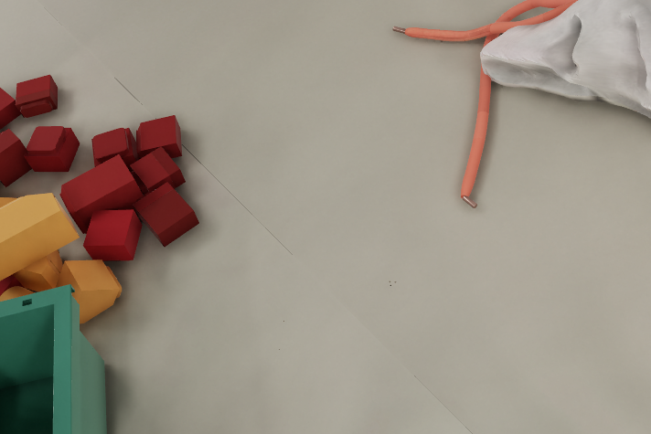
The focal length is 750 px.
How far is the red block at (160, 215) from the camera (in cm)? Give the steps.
Real size ≈ 3.3 cm
Endpoints: (147, 225), (184, 200)
Size in the image = √((184 − 147)² + (225 − 200)²) = 45 px
Distance from the camera = focal length × real size / size in the image = 750 × 3.3 / 45 = 55.0 cm
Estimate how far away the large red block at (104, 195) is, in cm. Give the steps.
Real size ≈ 5.3 cm
Endpoints: (69, 214), (134, 179)
Size in the image = √((134 − 69)² + (214 − 179)²) = 74 px
Distance from the camera = focal length × real size / size in the image = 750 × 5.3 / 74 = 53.7 cm
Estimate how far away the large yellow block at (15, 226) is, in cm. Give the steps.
Real size ≈ 4.4 cm
Endpoints: (4, 205), (35, 262)
Size in the image = √((35 − 4)² + (262 − 205)²) = 65 px
Distance from the camera = focal length × real size / size in the image = 750 × 4.4 / 65 = 50.8 cm
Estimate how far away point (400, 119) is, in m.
0.572
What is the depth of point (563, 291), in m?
0.465
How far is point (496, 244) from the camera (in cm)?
49.4
